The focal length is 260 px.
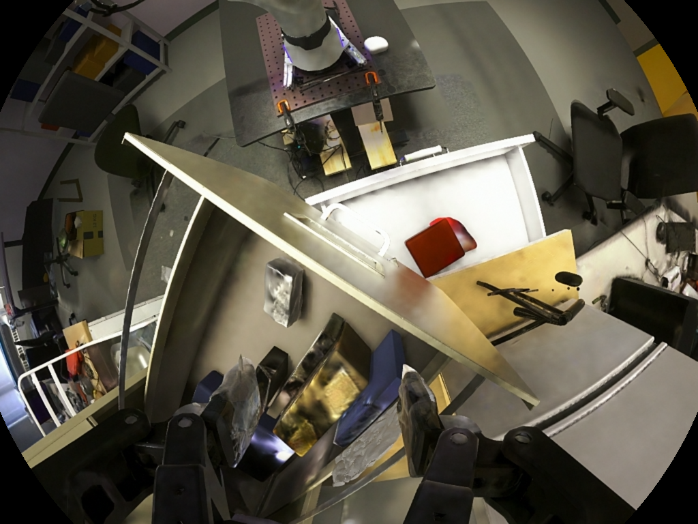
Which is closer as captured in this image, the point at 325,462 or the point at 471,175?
the point at 325,462

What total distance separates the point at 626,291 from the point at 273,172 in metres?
1.81

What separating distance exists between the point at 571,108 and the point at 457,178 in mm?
992

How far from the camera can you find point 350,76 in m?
0.59

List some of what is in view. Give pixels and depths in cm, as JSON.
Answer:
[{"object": "office chair", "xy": [614, 175], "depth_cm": 78.2}, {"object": "box", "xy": [300, 371], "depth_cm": 37.6}]

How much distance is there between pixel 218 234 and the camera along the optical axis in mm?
338

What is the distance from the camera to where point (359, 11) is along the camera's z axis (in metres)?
0.56

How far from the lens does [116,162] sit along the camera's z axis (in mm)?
1057

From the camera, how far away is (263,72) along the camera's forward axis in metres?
0.63

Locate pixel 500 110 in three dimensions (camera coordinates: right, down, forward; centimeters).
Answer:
(93.0, -93.0, 122.8)

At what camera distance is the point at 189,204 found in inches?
60.35

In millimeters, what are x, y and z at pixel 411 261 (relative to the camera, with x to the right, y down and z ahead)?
(166, -1, 685)

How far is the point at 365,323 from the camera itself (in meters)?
0.43

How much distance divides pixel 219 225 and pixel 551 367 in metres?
0.56

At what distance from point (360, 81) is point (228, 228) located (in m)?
0.54

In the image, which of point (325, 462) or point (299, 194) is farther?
point (299, 194)

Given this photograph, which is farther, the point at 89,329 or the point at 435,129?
the point at 435,129

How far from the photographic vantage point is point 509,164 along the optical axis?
60.2cm
